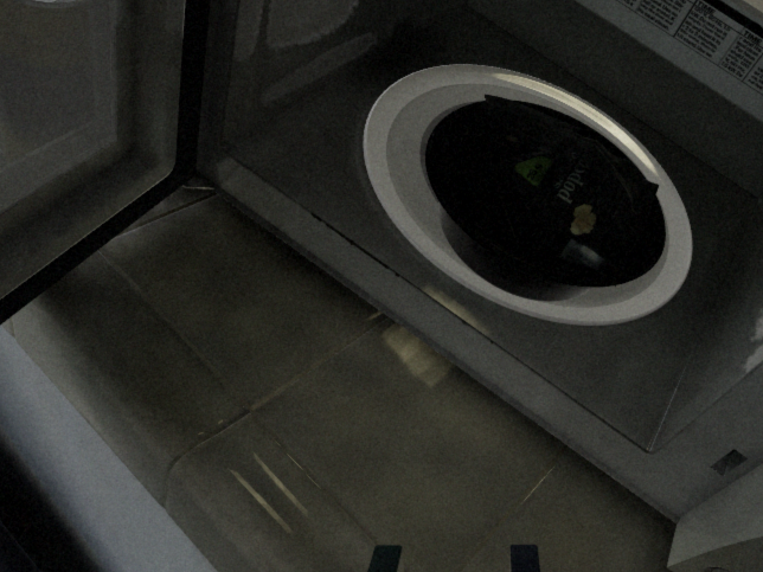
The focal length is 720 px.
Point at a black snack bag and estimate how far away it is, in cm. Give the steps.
Location: (588, 209)
Endpoints: (449, 143), (644, 227)
Size in pixels = √((644 - 449)² + (227 - 143)²) = 212 px
Physical size ≈ 14.1 cm
Depth = focal length × physical size / size in pixels = 720 × 14.1 / 212 = 47.9 cm
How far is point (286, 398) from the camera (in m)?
0.443
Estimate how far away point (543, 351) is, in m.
0.471
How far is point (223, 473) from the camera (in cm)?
39.6
